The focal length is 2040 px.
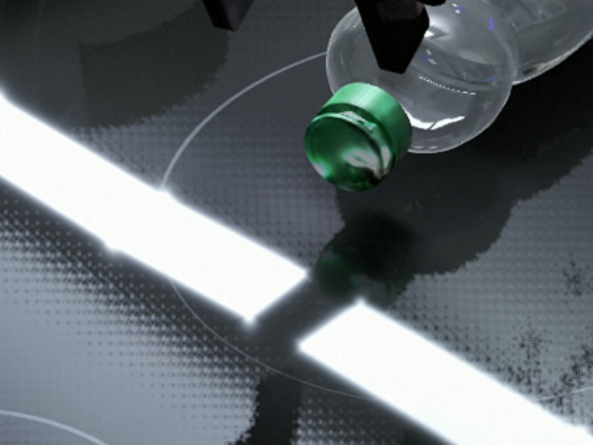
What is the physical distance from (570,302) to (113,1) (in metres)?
0.251

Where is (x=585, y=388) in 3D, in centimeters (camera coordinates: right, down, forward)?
(8.6, 4.9, 60.6)

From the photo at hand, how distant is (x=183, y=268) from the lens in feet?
2.178

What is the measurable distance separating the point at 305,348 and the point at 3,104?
0.593ft

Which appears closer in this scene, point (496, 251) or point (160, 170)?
point (496, 251)

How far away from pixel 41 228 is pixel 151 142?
5.8cm

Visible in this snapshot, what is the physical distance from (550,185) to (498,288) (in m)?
0.057

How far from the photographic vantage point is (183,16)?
2.577ft

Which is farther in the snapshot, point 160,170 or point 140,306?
point 160,170

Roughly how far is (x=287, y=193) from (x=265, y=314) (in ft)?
0.207

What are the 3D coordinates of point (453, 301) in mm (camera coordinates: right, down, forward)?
(49, 25, 641)

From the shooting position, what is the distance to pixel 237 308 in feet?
2.121

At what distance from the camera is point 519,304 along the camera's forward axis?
63.8 centimetres

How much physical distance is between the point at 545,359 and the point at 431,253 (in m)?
0.063

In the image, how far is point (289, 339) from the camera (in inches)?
24.91

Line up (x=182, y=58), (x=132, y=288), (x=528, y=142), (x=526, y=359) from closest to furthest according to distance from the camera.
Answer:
(x=526, y=359) → (x=132, y=288) → (x=528, y=142) → (x=182, y=58)

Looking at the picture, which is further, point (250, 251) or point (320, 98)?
point (320, 98)

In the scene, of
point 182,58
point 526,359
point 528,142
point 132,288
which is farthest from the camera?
point 182,58

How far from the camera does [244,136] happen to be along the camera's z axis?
2.361ft

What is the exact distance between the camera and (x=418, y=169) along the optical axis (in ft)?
2.287

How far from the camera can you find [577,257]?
25.74 inches

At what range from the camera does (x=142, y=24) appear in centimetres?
78.3

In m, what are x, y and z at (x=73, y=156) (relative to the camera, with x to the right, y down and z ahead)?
(-0.078, -0.023, 0.718)
